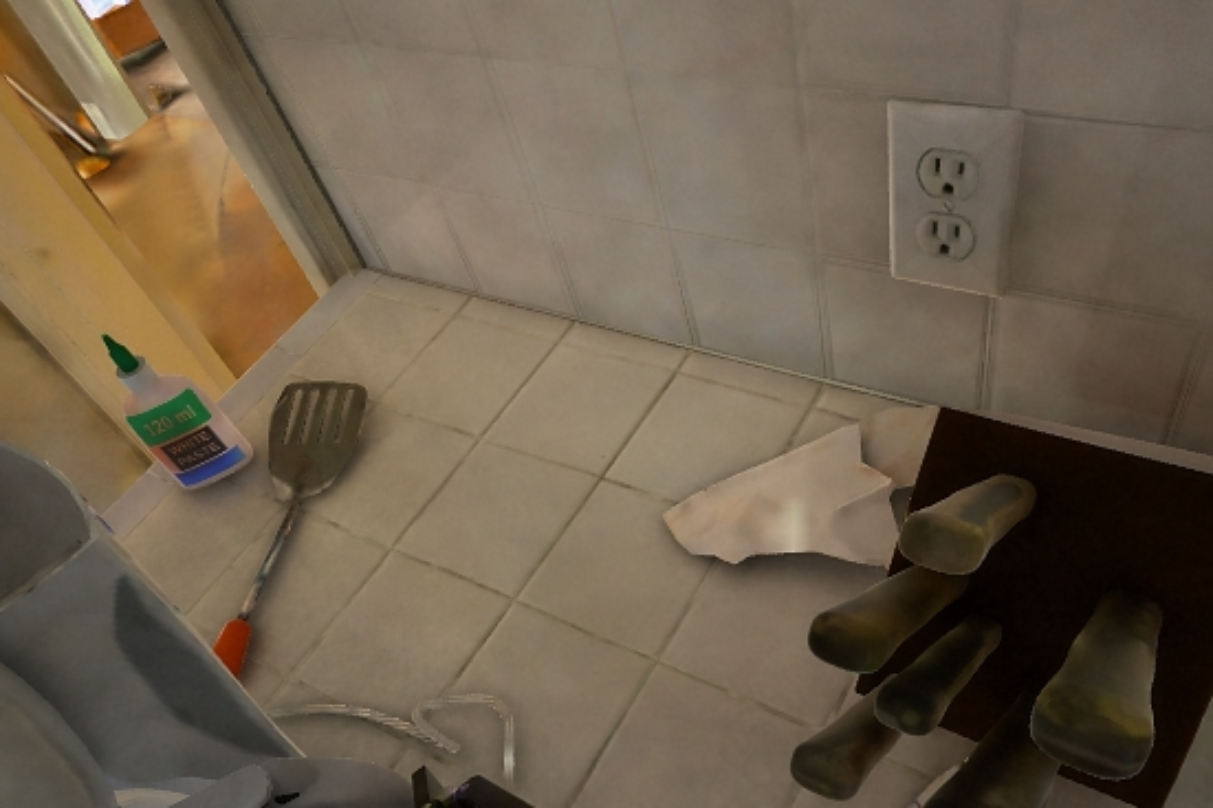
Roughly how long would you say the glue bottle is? about 140 mm
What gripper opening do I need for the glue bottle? about 59 mm
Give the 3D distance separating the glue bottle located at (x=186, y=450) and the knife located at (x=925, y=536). about 648 mm
